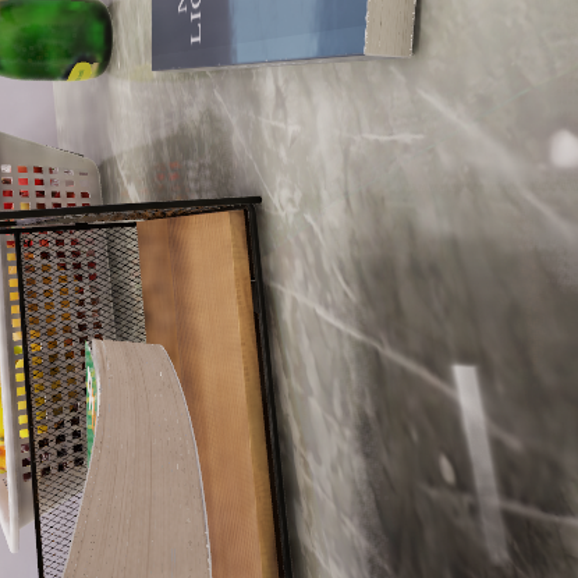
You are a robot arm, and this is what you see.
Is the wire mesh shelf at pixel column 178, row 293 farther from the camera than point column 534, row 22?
yep
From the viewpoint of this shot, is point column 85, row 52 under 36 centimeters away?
nope
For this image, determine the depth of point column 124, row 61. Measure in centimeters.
Somewhere near 47.4 centimeters.
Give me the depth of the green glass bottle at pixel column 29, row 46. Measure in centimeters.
45.0 centimeters, roughly.
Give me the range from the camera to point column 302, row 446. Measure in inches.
12.2 inches, roughly.
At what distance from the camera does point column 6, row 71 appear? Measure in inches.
Approximately 18.1 inches.
